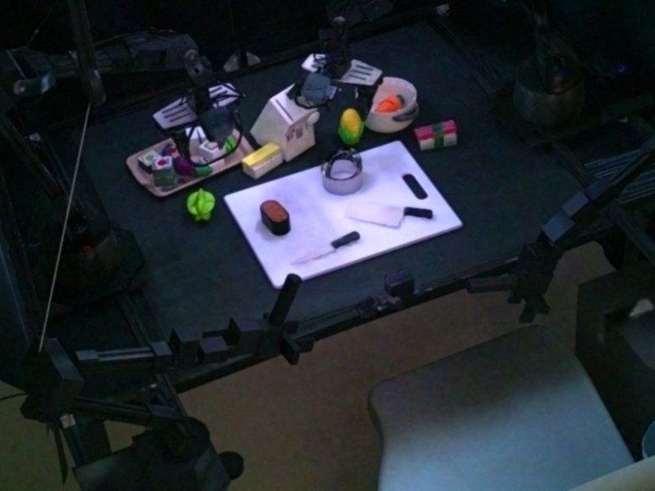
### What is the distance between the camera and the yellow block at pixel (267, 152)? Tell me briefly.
Roughly 9.4 feet from the viewpoint.

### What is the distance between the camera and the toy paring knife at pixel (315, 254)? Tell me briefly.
Roughly 8.8 feet from the viewpoint.

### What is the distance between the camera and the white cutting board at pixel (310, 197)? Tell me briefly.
Roughly 9.2 feet from the viewpoint.

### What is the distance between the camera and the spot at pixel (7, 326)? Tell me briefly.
Roughly 7.1 feet from the viewpoint.

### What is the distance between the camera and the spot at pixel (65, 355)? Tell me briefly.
Roughly 6.8 feet from the viewpoint.

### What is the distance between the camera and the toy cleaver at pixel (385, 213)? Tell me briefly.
Roughly 9.0 feet from the viewpoint.

